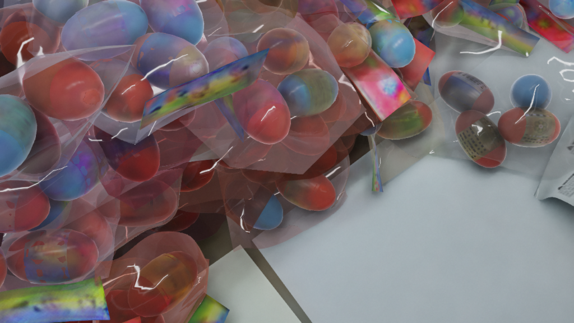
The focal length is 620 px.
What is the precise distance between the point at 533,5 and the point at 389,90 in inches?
8.18

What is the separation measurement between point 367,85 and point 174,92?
151 millimetres

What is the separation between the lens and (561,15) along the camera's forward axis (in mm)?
507

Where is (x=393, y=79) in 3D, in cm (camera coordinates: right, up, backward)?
(7.1, 5.4, -41.3)

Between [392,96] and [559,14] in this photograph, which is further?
[559,14]

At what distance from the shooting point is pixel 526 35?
499 millimetres

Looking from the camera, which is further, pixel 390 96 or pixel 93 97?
pixel 390 96

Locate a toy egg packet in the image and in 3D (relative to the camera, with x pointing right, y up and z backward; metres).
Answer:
(68, 100), at (-0.093, 0.026, -0.263)

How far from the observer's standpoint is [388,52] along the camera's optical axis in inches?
16.00

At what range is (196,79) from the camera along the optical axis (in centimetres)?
29.9

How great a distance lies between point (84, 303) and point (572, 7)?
16.77 inches

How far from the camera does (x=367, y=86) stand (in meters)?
0.40

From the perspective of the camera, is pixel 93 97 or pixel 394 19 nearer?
pixel 93 97

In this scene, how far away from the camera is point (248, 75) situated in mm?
319

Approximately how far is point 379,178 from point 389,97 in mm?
57

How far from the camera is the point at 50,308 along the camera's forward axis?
30.1 cm

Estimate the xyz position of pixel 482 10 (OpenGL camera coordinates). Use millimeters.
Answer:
(152, 118, -485)

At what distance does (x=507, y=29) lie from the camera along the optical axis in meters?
0.49
